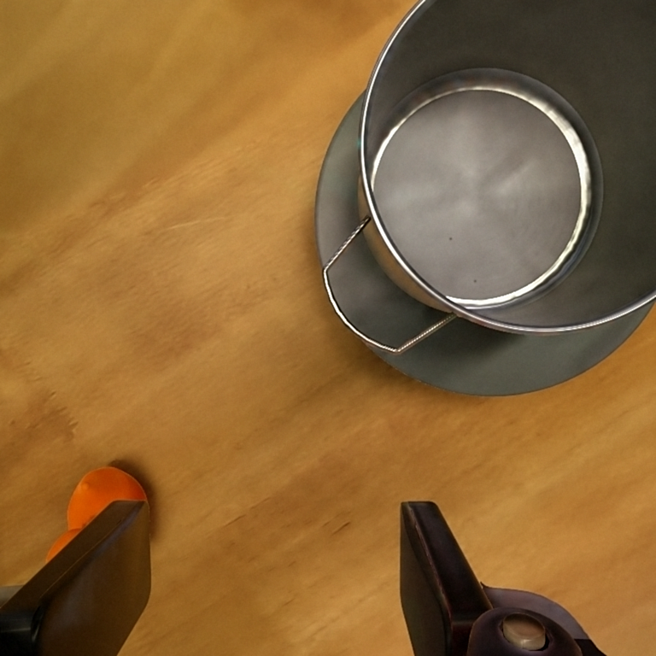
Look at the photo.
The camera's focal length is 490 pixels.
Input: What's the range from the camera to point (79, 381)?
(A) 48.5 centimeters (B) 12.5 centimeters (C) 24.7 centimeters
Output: (C)
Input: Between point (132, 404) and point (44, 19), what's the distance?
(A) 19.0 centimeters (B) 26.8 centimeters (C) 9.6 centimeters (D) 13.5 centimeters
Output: (A)
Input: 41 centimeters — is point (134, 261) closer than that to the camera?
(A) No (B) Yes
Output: (B)
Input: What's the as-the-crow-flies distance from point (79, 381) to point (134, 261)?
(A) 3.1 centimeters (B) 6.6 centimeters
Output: (B)
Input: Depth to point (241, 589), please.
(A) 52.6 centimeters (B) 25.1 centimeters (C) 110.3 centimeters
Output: (B)
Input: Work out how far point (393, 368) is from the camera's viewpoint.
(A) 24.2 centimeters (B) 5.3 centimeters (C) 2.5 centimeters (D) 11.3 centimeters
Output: (A)
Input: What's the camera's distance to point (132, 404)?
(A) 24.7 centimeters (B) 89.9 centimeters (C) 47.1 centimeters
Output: (A)
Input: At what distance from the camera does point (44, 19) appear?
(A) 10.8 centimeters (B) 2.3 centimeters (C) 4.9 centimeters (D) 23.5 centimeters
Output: (D)
